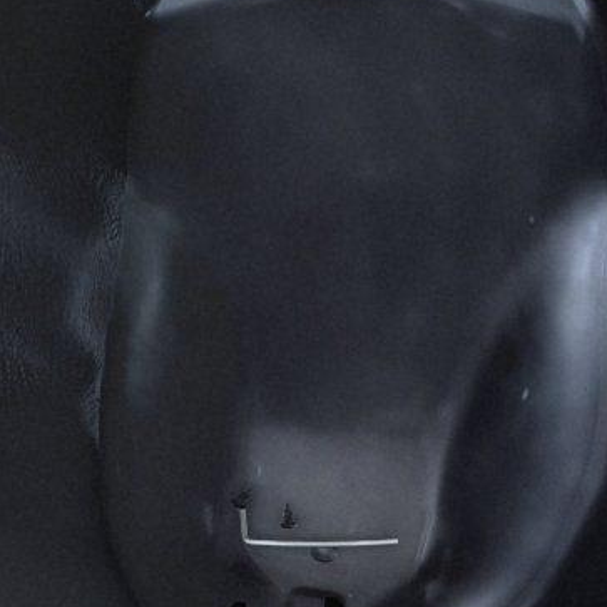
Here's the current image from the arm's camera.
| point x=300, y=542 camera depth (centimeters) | 22 |
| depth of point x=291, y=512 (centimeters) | 23 |
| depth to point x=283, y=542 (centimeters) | 22 |
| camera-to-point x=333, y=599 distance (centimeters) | 8 |
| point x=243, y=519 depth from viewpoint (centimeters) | 23 |
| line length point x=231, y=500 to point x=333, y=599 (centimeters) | 18 |
